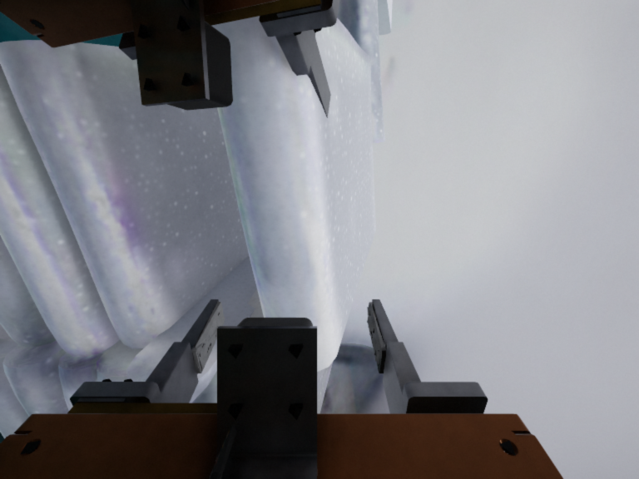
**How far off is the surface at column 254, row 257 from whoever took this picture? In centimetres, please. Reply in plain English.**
Measured from the camera, the surface at column 254, row 257 is 18.0 centimetres away.

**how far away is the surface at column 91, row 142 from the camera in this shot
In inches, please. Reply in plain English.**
Measured from the camera, the surface at column 91, row 142 is 7.0 inches away.

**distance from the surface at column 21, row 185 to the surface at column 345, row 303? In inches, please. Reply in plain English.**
The 3D distance between the surface at column 21, row 185 and the surface at column 345, row 303 comes to 9.2 inches.

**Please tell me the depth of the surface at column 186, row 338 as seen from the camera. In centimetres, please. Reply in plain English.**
The depth of the surface at column 186, row 338 is 14.3 centimetres.

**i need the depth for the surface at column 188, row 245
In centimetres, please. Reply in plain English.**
Relative to the camera, the surface at column 188, row 245 sits at a depth of 26.5 centimetres.

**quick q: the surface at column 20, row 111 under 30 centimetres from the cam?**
Yes

